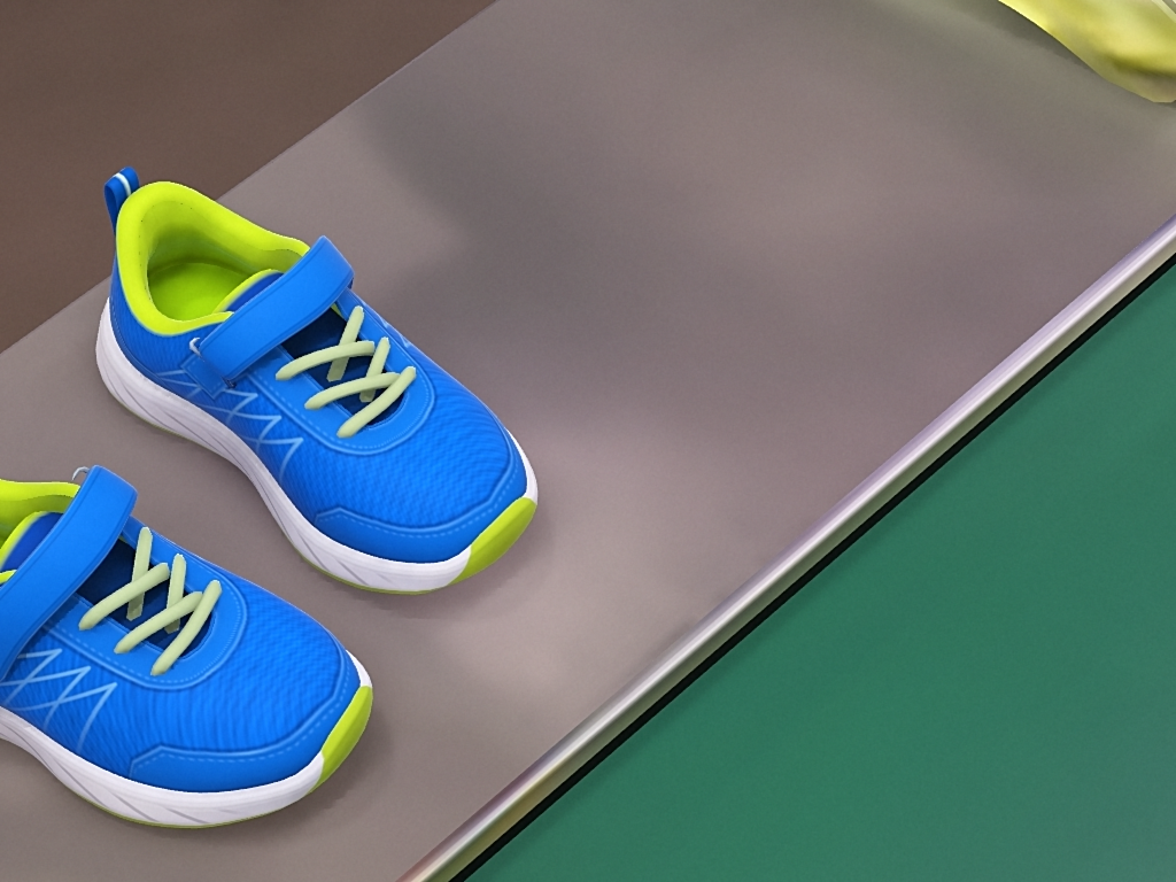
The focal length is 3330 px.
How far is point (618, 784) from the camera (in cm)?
102.3
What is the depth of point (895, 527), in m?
1.087
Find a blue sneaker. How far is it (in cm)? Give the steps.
Location: (95, 682)
Opposite edges: (56, 777), (213, 563)
Size in the image = √((213 - 56)² + (777 - 563)²) = 265 px
Actual size ≈ 7.8 cm
Distance from the camera = focal length · actual size / size in the image = 3330 · 7.8 / 265 = 98.0 cm
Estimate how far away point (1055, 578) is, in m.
1.075
